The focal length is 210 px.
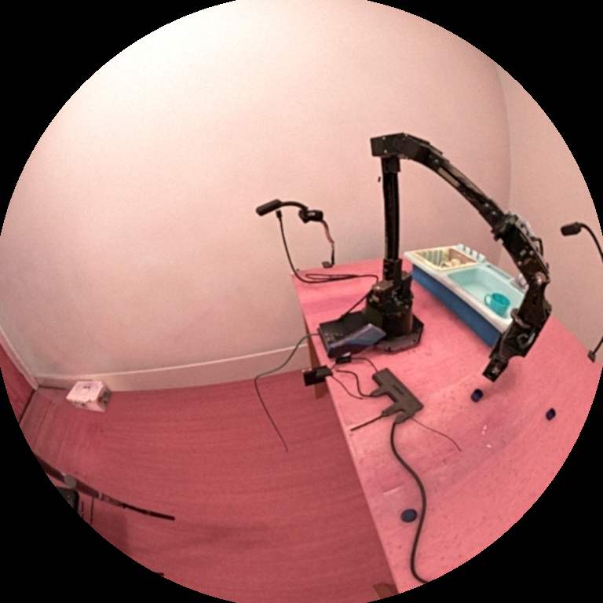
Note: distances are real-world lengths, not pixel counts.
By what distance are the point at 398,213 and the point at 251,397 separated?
3.944 ft

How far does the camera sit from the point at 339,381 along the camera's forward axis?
0.358 metres

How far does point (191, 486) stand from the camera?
2.201 feet

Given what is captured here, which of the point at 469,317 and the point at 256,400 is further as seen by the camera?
the point at 256,400

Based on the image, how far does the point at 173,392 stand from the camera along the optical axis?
119.5 centimetres

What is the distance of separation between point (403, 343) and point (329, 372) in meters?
0.164

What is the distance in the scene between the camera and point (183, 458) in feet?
2.640

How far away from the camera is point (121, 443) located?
80.4cm

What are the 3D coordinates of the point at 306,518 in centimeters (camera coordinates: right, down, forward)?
(2.1, 91.2, 55.8)

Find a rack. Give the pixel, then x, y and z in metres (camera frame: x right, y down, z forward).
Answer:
[458, 262], at (0.515, -0.128, 0.559)

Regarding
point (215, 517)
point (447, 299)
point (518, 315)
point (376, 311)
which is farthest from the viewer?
point (215, 517)

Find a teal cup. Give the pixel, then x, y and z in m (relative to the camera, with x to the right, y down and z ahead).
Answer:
(501, 301), at (0.533, -0.001, 0.389)

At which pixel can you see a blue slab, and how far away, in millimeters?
[345, 344], 353 millimeters

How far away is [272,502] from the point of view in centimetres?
63.4

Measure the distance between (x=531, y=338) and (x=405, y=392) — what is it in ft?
0.723

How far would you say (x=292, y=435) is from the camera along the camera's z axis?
36.74 inches

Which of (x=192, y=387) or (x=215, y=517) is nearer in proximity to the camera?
(x=215, y=517)

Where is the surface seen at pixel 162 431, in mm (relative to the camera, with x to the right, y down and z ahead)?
(-855, 797, 934)

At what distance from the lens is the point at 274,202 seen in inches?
22.21

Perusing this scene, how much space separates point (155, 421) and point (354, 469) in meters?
1.216
